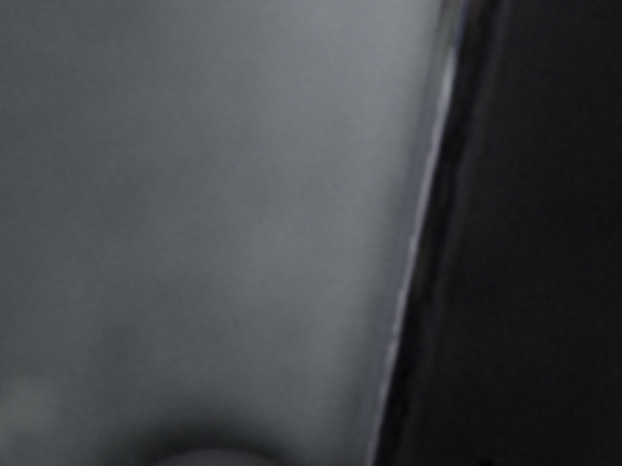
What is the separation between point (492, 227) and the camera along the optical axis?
0.200m

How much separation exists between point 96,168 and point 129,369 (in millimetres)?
32

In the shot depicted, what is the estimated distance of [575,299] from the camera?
205 mm

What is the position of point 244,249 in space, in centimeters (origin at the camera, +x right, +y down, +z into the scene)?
(-1.0, 0.2, 21.5)

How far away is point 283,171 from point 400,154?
17 millimetres

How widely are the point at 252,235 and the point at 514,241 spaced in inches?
1.50

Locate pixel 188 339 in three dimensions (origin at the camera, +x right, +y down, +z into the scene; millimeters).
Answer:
(-18, 16, 220)

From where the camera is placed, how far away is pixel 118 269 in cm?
21.5

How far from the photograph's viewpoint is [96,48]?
20.3 cm

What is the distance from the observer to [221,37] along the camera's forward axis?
203mm

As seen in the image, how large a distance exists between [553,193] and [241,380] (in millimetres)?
56

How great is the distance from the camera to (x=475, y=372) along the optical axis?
0.208 meters

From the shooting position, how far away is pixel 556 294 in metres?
0.204

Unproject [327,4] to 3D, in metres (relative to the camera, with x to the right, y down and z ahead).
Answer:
(0.002, -0.031, 0.202)

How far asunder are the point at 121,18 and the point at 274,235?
38mm

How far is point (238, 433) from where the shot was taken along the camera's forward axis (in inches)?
8.93

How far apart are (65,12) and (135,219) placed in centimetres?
3.1

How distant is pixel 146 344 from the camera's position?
0.723ft
